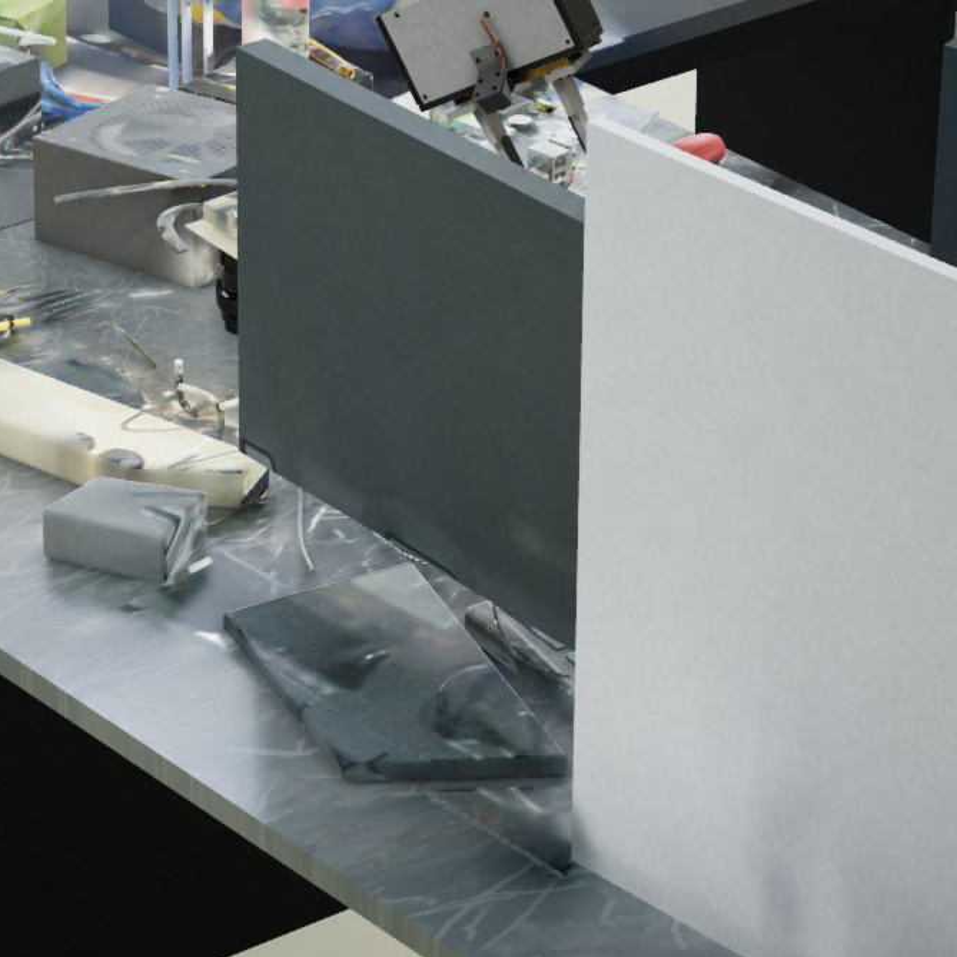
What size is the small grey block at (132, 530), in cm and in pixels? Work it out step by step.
True span ~ 11.5 cm
Endpoints: (41, 516), (204, 541)
Span in the image = sqrt((204 - 41)**2 + (541 - 516)**2) = 165 px
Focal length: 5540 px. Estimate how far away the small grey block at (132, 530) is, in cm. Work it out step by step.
Distance from the camera = focal length * true span / span in the image = 5540 * 11.5 / 165 = 386.1 cm
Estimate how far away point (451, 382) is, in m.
3.565
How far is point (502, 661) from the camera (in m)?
3.682
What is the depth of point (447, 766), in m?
3.550
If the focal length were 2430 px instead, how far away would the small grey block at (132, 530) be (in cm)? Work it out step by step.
Distance from the camera = focal length * true span / span in the image = 2430 * 11.5 / 165 = 169.4 cm
